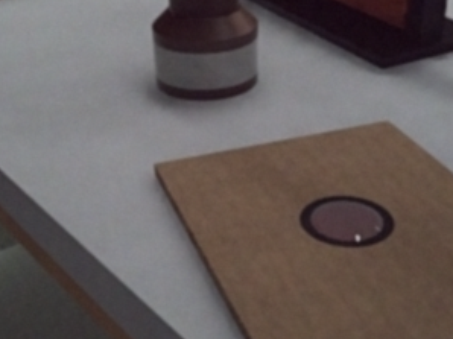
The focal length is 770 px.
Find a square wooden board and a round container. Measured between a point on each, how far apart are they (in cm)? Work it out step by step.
Square wooden board: at (399, 247), depth ≈ 25.0 cm
Round container: at (224, 60), depth ≈ 36.0 cm
Offset across the image ≈ 8.9 cm
Depth offset = 36.0 − 25.0 = 11.0 cm
Total distance = √(offset across the image² + depth offset²) = √(8.9² + 11.0²) = 14.1 cm
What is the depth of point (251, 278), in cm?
23.9
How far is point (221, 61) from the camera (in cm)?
36.0
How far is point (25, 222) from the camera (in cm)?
31.5
